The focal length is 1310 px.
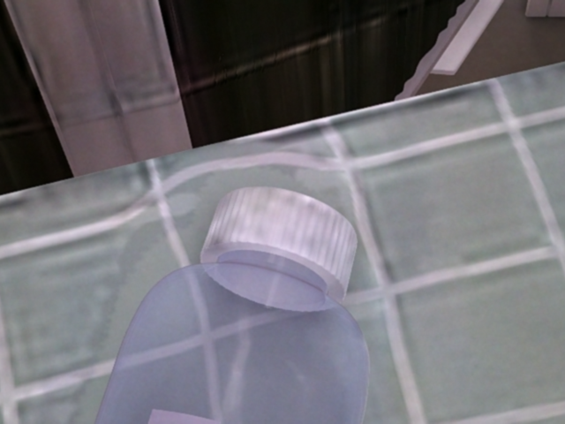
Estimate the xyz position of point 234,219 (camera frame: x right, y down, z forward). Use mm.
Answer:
(-11, 2, 289)

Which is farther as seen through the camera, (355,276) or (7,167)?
(7,167)

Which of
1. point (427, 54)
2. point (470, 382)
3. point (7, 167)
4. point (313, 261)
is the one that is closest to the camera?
point (313, 261)

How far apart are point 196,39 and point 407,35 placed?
0.327 meters

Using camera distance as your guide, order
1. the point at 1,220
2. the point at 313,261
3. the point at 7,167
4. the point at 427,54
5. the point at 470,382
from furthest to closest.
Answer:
the point at 427,54 > the point at 7,167 > the point at 1,220 > the point at 470,382 > the point at 313,261

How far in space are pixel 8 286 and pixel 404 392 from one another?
104 millimetres

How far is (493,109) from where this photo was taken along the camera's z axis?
34.8 centimetres

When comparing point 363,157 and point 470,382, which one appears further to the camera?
point 363,157

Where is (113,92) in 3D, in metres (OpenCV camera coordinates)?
(-0.072, -0.051, 0.554)

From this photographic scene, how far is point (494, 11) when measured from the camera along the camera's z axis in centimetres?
103.1

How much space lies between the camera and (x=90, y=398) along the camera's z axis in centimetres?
31.6

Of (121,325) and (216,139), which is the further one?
(216,139)

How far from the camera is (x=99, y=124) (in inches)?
22.45

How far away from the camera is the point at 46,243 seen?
0.337m

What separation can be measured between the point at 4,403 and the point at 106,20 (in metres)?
0.230

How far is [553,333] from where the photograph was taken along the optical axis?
0.317 metres

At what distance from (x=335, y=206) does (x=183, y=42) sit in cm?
24.8

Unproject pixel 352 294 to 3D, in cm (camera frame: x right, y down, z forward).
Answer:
(1.7, 2.1, 32.5)

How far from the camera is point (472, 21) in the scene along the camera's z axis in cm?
102.5

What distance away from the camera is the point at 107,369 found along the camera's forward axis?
319 millimetres

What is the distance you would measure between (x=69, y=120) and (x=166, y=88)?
0.146 feet

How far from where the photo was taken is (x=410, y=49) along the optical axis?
0.895 m

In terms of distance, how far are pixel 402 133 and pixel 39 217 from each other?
98 mm
